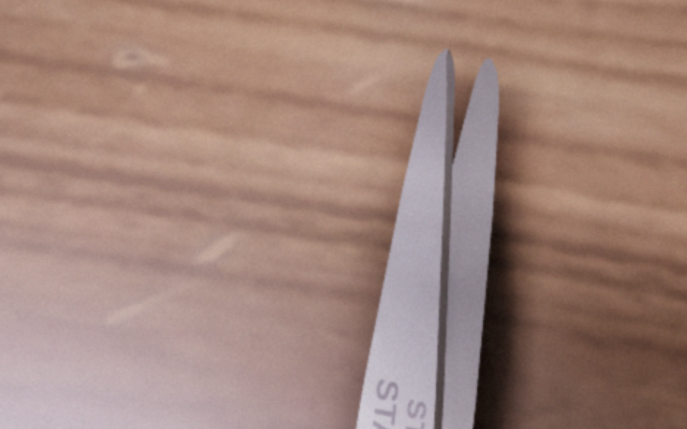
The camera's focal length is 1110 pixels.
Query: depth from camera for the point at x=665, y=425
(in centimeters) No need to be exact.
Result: 17 cm.
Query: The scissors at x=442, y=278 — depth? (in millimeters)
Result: 163 mm.
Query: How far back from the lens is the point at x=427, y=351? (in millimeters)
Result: 160 mm.
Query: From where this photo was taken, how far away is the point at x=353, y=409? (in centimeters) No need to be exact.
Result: 17 cm.
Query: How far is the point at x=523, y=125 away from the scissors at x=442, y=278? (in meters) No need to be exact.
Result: 0.04 m.
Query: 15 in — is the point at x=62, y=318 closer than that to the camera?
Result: Yes.
